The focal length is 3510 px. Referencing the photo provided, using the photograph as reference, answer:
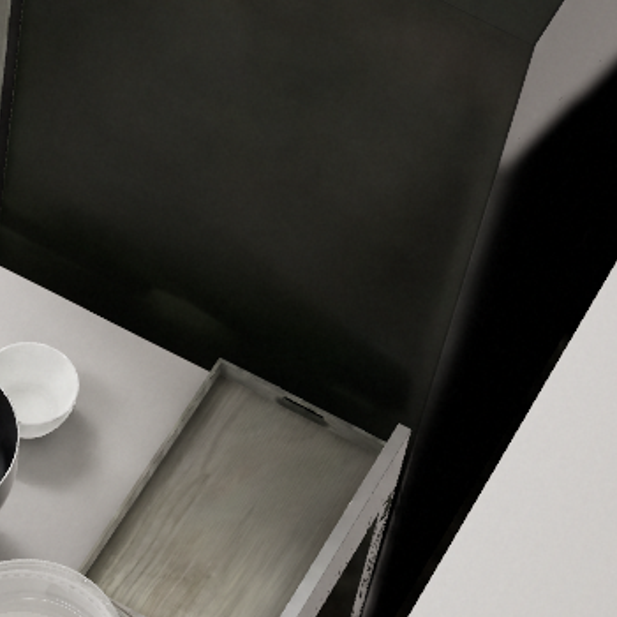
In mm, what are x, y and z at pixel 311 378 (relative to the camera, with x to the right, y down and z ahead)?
(4, 95, 4786)

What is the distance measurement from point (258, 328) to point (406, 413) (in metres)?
0.23

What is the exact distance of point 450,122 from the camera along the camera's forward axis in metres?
4.24

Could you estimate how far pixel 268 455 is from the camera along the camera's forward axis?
4694 millimetres

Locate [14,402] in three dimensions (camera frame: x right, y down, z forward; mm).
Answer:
(-393, 126, 4689)

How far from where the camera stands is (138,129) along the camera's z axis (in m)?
4.56

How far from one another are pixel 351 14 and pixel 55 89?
1.826 ft

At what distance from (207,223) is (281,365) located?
269mm

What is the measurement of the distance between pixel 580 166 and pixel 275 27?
35.20 inches

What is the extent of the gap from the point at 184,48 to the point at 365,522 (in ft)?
2.29

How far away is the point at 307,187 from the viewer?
447.4cm

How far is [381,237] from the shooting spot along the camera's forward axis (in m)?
4.47

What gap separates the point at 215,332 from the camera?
481.7 centimetres

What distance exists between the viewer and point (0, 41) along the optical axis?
4.56 meters

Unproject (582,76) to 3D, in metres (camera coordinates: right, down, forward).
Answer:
(0.357, -0.302, 4.586)

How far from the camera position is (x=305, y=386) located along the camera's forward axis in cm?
480.8

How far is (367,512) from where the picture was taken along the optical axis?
4.61m

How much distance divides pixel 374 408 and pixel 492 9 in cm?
84.4
